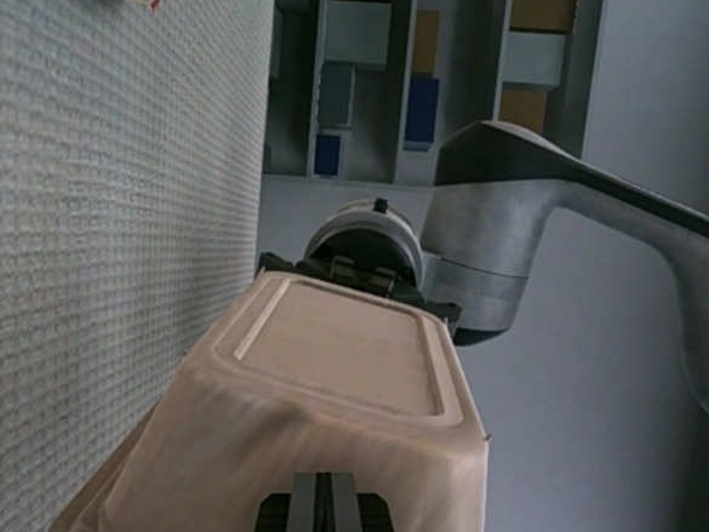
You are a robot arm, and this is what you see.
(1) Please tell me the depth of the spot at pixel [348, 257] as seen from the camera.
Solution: Depth: 17.5 inches.
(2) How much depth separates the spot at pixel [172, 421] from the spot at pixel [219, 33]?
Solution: The spot at pixel [219, 33] sits 15.4 inches further back.
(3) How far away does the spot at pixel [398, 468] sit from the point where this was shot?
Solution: Depth: 6.4 inches.
